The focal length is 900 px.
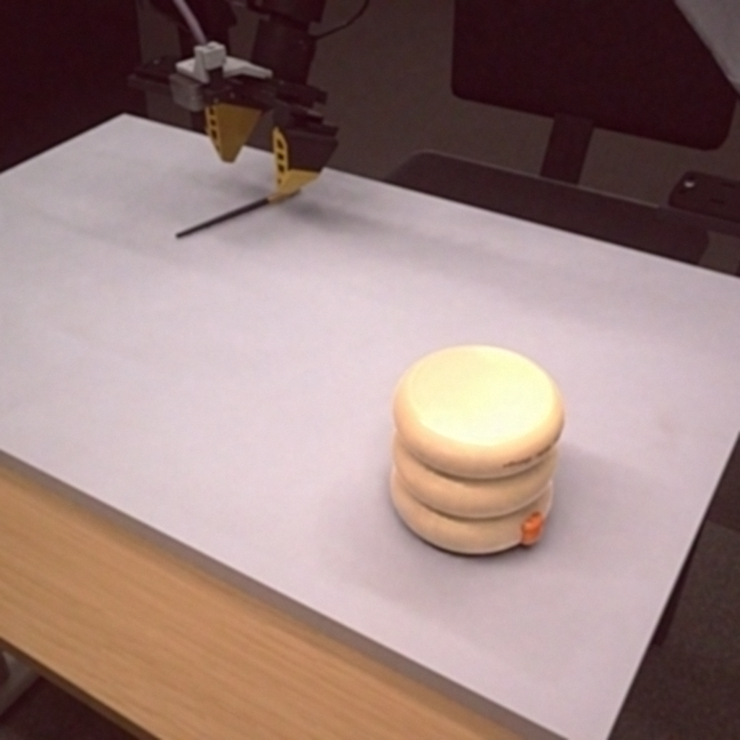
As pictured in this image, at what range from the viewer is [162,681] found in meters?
0.519

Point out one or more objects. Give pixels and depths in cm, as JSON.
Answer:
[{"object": "black brush", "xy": [205, 224], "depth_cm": 89.2}, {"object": "cream ribbed cup", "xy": [499, 436], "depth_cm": 50.8}]

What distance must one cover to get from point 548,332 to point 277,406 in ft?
0.779

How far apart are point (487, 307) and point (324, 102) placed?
254 millimetres

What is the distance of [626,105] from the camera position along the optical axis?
1.310m

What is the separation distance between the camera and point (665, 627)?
4.007 ft

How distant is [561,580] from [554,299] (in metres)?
0.311

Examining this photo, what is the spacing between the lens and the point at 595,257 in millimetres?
847

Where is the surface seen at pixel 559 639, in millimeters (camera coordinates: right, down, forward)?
(108, 154, 516)

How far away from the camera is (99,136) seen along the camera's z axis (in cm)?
107.5

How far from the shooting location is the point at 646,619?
0.526 metres

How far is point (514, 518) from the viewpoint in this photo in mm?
548

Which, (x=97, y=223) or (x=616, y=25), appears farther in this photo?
(x=616, y=25)

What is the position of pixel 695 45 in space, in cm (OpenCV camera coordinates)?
(43.9, -43.7, 121.6)

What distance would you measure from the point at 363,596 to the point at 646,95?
996mm

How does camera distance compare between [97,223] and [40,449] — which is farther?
[97,223]

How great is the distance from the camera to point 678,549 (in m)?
0.568

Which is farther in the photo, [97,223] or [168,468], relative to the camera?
[97,223]
